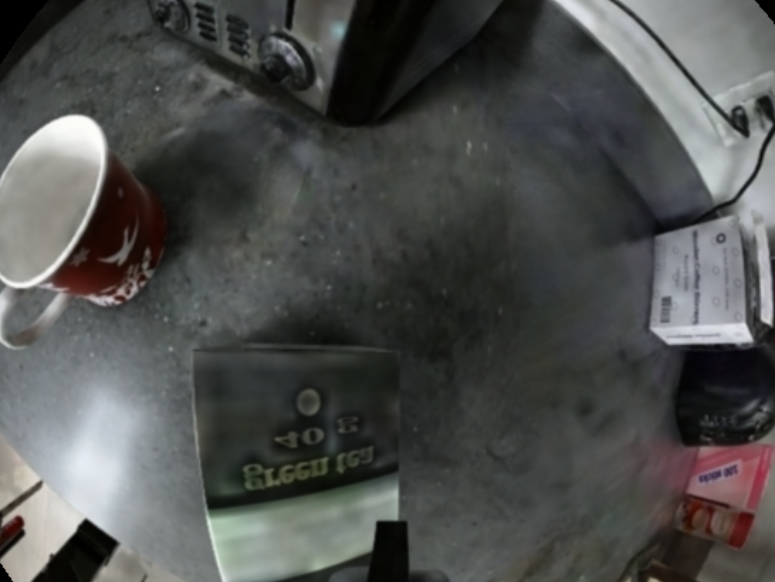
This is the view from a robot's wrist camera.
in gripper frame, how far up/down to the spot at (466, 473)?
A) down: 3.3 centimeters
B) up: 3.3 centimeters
A

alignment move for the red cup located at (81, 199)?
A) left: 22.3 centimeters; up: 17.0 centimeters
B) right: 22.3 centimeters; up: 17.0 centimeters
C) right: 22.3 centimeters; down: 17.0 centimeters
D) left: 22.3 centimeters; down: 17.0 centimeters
A

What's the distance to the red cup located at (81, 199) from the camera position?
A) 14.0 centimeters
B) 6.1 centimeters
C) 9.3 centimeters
A

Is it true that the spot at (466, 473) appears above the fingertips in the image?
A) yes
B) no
A

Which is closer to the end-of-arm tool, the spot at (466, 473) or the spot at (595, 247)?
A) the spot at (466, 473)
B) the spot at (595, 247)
A

